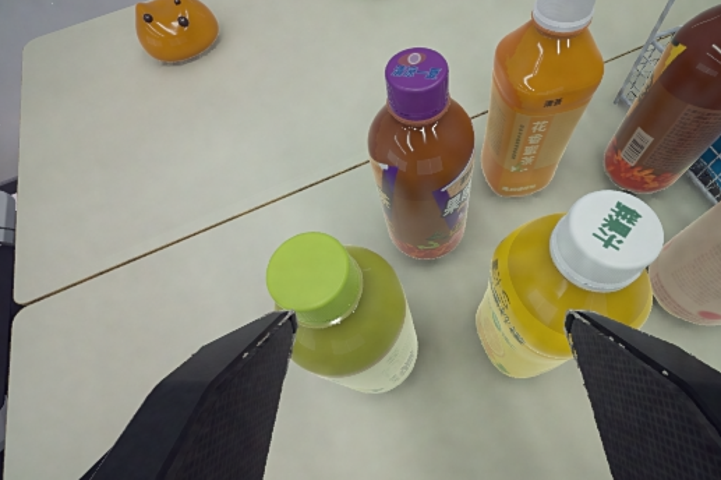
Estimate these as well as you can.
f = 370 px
[request] Tell me the distance from the viewpoint to the orange drink bottle at pixel (557, 94).
[reply] 20.9 centimetres.
[request] Gripper vs the orange drink bottle at pixel (557, 94) in the camera picture: move up or move down to point straight at it?
[reply] Up.
[request] Does the extended centerline of the gripper come within 2 centimetres of the green-capped drink bottle at pixel (375, 345)? (yes/no)
[reply] No.
[request] The green-capped drink bottle at pixel (375, 345) — how far ahead of the fingertips along the approach axis?
[reply] 4.5 centimetres.
[request] On which side, left or right, of the fingers is the orange drink bottle at pixel (557, 94)?
[reply] Right.
[request] How far away is the purple-capped drink bottle at pixel (426, 156) from the hand's fingertips?
[reply] 11.8 centimetres.
[request] To aim at pixel (48, 384), where should the TCP go, across and up or down?
[reply] Left: 27.4 centimetres; down: 18.5 centimetres.
[request] How far forward until the jaws are level with pixel (48, 384)?
[reply] 12.5 centimetres.
